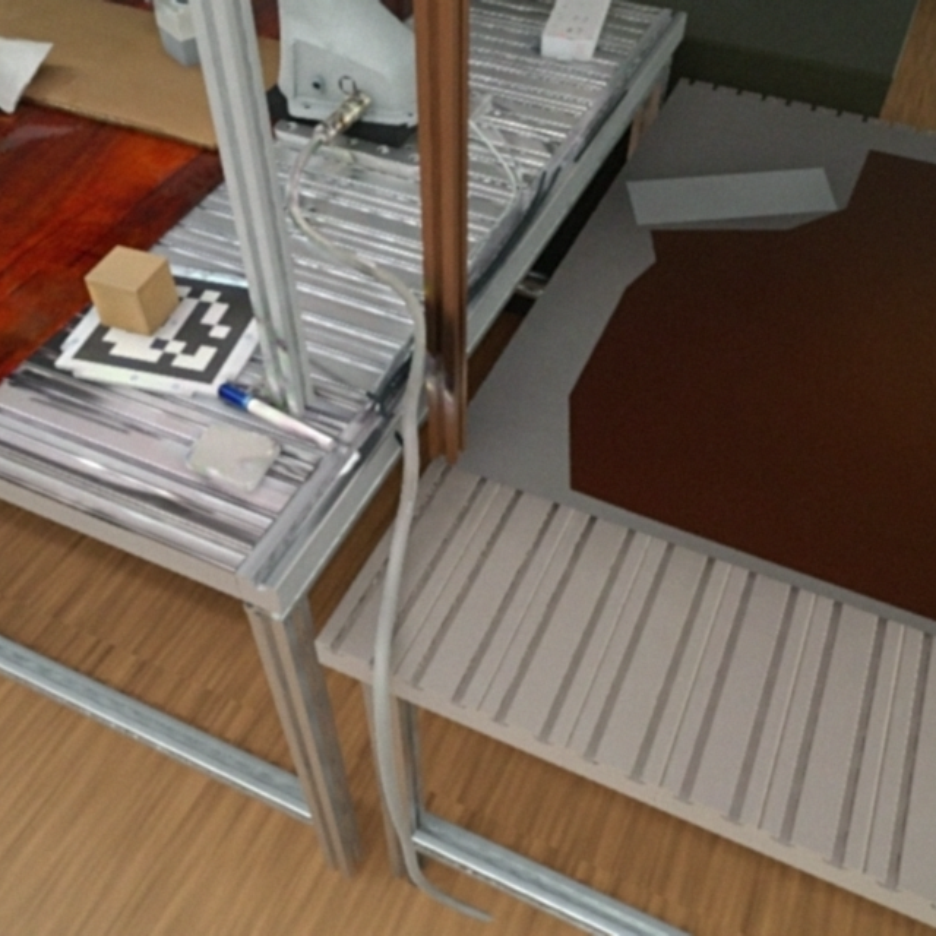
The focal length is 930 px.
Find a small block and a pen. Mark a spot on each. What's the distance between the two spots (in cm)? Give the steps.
Small block: at (129, 293), depth ≈ 90.0 cm
Pen: at (323, 440), depth ≈ 83.8 cm
Offset in the image plane ≈ 24.5 cm
Depth offset = 90.0 − 83.8 = 6.2 cm
Distance = √(offset in the image plane² + depth offset²) = √(24.5² + 6.2²) = 25.3 cm
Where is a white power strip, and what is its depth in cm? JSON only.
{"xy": [585, 22], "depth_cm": 137.8}
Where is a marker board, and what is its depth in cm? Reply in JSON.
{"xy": [209, 348], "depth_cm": 93.1}
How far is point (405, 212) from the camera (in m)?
1.100
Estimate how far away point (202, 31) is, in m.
0.613
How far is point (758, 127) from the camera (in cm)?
143.6
